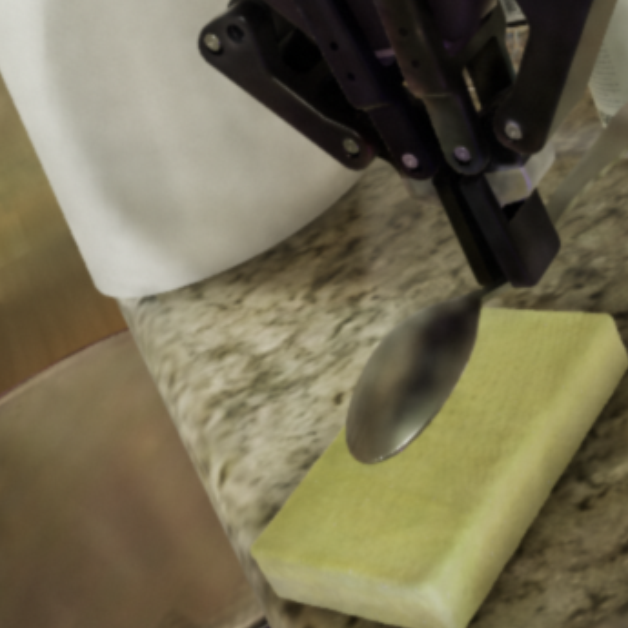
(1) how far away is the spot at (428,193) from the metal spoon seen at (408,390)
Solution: About 0.06 metres, straight-line.
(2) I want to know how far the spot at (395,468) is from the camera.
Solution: Estimated at 0.41 metres.
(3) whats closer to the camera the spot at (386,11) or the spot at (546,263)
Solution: Pretty sure it's the spot at (386,11).
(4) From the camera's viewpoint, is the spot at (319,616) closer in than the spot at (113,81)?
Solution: yes
